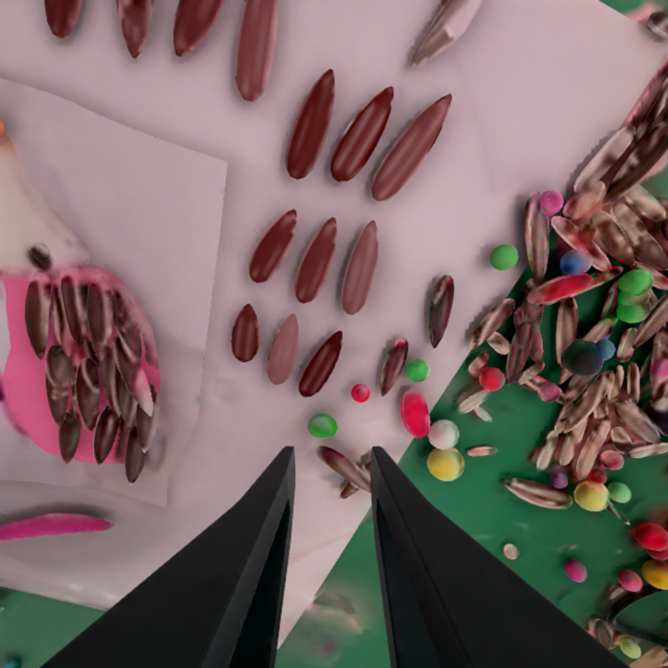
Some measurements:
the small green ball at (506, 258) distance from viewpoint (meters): 0.099
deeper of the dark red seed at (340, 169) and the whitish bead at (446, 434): whitish bead
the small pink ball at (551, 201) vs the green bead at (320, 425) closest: small pink ball
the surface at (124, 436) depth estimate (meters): 0.126
